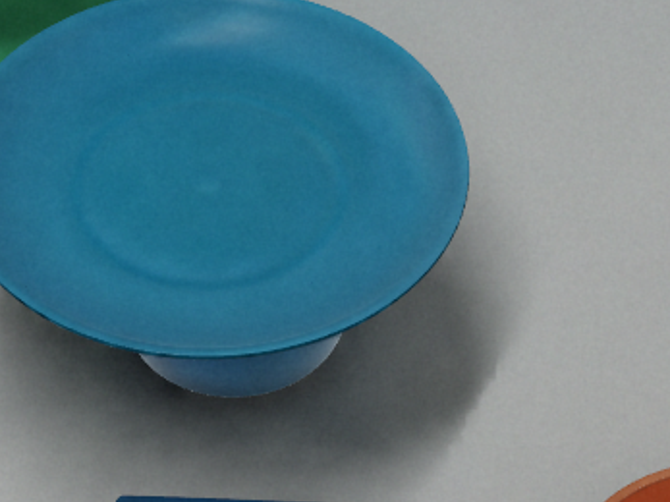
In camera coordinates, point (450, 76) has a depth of 43.6in.
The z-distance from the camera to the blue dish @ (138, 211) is 40.3in.
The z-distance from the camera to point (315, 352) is 41.2in.
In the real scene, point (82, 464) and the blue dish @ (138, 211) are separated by 2.1in, point to point.
